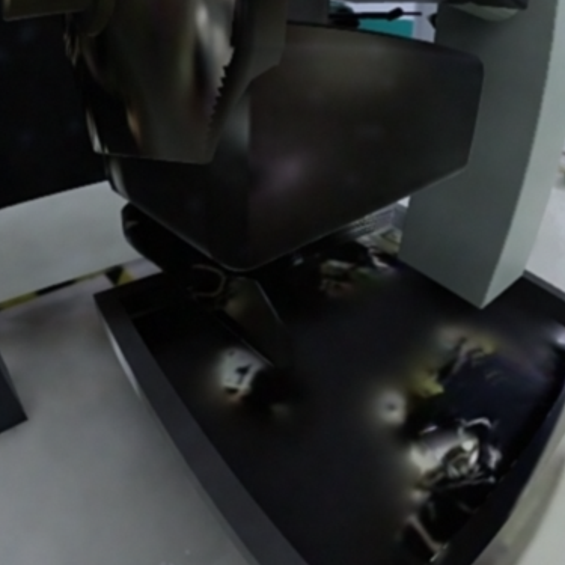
- In this picture, how far from the camera is pixel column 421, row 47? Tell me briefly.
- Estimated at 261 millimeters.
- In this picture, how far from the camera is pixel column 82, row 20? Tell me briefly.
- Estimated at 170 millimeters.
- In this picture, how far from the camera is pixel column 372, row 85? Tell me briefly.
- Estimated at 229 millimeters.
- In this picture, how far from the camera is pixel column 33, row 95? Tell me briefly.
- Estimated at 520 millimeters.
- In this picture, how far from the camera is pixel column 183, row 97? Tell me briefly.
- Estimated at 178 millimeters.
- In this picture, how far from the camera is pixel column 23, row 174? Tell me briefly.
- Estimated at 573 millimeters.
- Checking: how far is pixel column 458, row 12 from my camera right now? Tell me briefly.
- Close to 432 millimeters.
- Pixel column 23, row 174 is how far from pixel column 33, row 95? Answer in a sentence.
- I get 134 millimeters.
